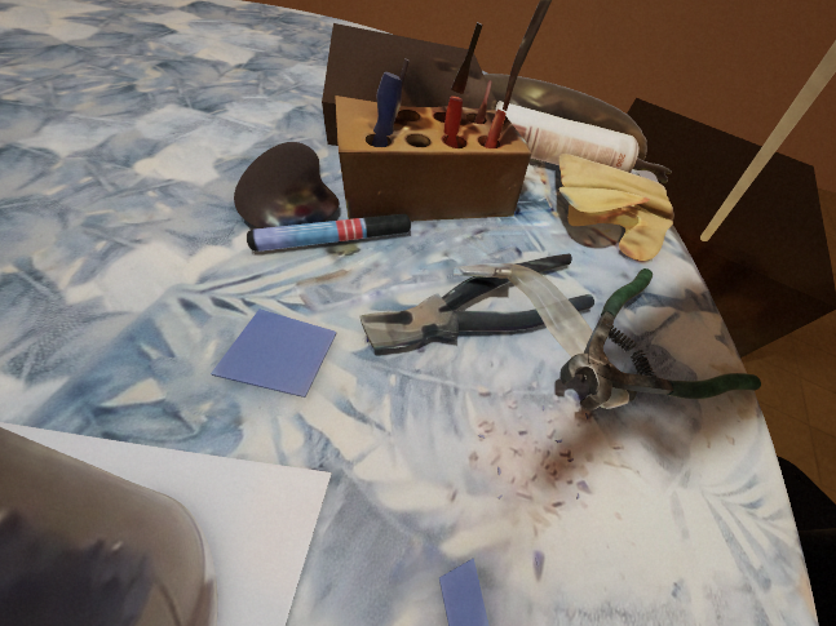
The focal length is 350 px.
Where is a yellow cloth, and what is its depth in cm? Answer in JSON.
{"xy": [591, 185], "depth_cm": 39.1}
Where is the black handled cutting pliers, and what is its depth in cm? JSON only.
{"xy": [402, 328], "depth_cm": 25.9}
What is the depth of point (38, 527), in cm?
9.4
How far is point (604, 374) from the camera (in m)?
0.240
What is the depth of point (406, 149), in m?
0.305
